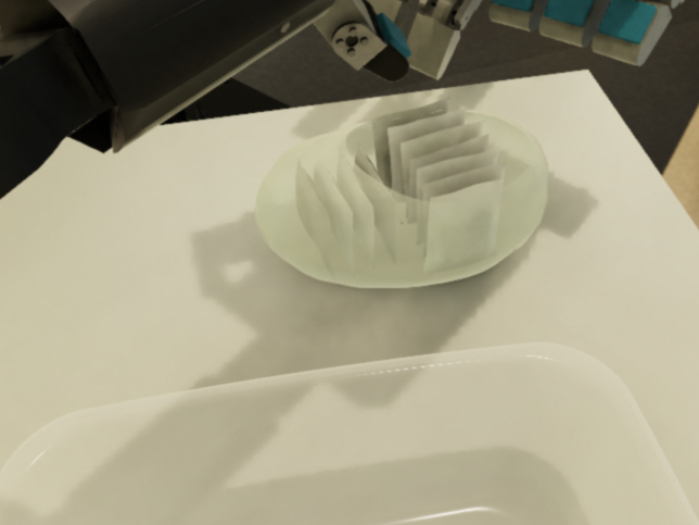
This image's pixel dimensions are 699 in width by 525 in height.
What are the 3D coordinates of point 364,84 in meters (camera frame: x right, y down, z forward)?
(0.037, -0.446, 1.889)

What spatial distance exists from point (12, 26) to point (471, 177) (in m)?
0.270

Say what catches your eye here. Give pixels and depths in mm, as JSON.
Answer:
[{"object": "translucent container", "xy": [295, 220], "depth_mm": 406}]

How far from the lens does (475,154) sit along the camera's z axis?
0.415 meters

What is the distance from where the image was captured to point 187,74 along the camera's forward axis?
0.600ft

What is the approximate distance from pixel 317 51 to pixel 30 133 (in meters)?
1.921

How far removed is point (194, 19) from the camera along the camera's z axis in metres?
0.178

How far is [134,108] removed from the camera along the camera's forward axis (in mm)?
175

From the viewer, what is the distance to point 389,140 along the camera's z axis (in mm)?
439

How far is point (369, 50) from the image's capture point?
1.173 ft

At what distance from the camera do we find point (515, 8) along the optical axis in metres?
0.392

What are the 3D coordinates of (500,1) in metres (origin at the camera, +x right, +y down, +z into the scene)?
(0.080, -0.137, 0.396)

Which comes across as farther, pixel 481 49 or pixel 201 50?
pixel 481 49

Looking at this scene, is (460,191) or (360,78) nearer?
(460,191)

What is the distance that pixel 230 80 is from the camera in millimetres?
1269

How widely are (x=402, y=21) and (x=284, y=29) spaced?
25.6 cm

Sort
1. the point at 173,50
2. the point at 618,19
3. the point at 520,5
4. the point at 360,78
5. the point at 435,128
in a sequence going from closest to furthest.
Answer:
the point at 173,50, the point at 618,19, the point at 520,5, the point at 435,128, the point at 360,78

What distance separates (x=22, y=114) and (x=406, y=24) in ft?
6.677
